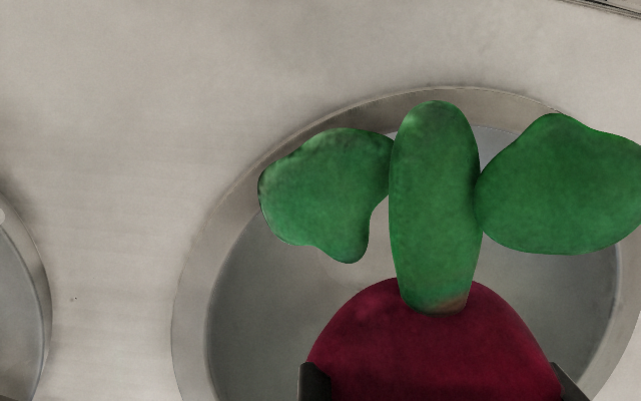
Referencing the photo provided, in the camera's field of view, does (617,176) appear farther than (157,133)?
No

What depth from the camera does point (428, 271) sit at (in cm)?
14.4

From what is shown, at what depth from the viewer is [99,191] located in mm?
194

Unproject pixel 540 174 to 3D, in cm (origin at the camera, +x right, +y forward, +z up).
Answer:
(4.3, 13.5, 0.5)

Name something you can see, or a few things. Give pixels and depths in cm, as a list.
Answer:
- magenta radish plushy (429,337): 14.3 cm

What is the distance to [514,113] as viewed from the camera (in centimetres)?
20.4

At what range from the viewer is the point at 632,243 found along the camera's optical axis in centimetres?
23.3

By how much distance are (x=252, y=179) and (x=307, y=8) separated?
5.0cm

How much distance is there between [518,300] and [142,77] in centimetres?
17.9

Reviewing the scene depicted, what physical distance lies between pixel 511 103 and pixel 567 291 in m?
0.10

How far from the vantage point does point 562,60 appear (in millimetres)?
204

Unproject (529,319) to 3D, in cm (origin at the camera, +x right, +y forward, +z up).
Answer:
(8.5, 27.9, -4.8)

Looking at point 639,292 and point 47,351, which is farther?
point 639,292

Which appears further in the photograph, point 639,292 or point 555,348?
point 555,348

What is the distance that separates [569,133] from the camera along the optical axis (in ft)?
0.44

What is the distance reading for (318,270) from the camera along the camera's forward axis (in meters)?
0.29

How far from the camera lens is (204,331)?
216mm

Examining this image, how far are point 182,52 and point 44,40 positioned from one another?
0.113ft
